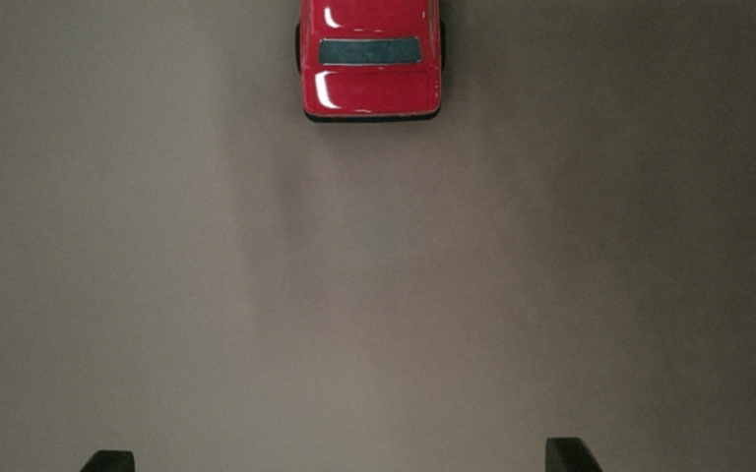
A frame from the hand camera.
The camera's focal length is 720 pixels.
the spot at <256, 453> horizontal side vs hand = left
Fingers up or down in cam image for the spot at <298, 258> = up
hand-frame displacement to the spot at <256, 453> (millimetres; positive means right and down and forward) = (-38, 48, 102)
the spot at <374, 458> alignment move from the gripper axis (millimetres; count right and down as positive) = (7, 50)
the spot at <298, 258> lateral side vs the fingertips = left
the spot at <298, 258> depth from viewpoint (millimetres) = 258
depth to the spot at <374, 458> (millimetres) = 273
